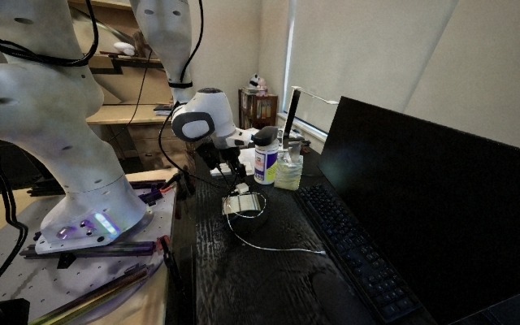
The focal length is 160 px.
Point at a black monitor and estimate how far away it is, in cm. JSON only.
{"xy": [395, 192], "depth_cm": 36.7}
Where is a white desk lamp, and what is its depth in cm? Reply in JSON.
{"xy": [295, 97], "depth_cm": 86.6}
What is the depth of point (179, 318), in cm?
79.1
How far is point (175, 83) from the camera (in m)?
0.460
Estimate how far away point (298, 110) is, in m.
1.554
